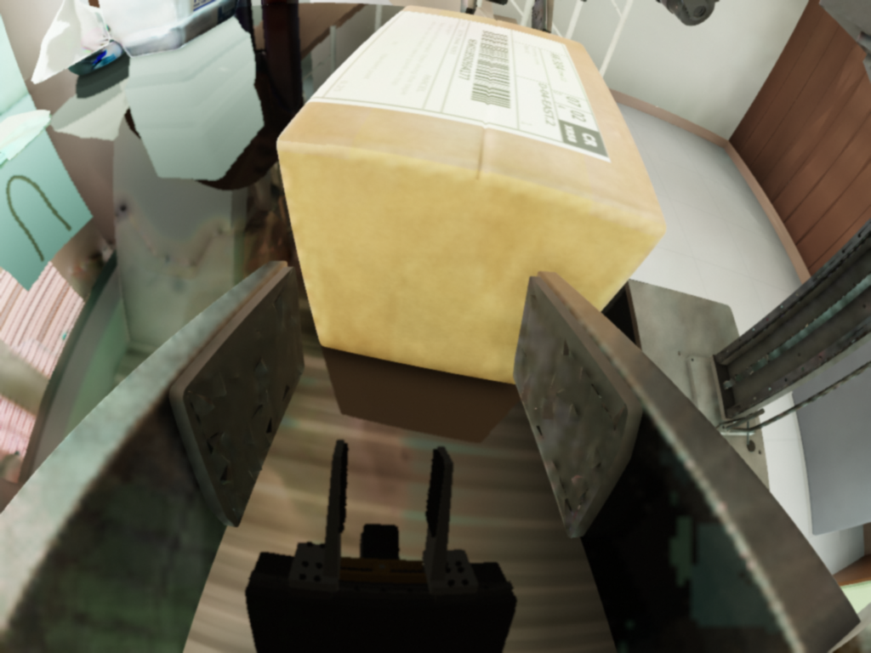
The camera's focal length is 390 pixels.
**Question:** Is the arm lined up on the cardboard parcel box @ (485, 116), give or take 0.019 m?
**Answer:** nope

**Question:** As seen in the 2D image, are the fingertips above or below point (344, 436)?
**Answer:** The fingertips appear above point (344, 436) in the 2D image.

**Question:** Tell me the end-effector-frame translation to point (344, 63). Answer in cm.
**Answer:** The TCP reaches point (344, 63) after a tool-frame translation of 1.9 cm to the left, 6.2 cm up and 4.4 cm forward.

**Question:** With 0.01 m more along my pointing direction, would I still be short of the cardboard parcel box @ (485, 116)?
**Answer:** yep

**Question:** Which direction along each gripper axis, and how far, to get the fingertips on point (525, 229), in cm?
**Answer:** The gripper should go 2.5 cm to the right, 1.8 cm up and 0.8 cm forward.

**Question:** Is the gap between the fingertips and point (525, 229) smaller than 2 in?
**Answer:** yep

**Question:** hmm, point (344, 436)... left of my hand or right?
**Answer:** From what I can see, left.

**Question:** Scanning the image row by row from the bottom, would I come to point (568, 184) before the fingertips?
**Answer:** Nope.

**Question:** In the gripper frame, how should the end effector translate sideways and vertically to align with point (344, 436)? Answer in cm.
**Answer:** The alignment correction needed for point (344, 436) in the end effector's frame is 2.5 cm to the left and 5.6 cm down.

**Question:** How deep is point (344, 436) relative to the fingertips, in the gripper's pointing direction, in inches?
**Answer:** Roughly 1.1 in ahead of the tips.

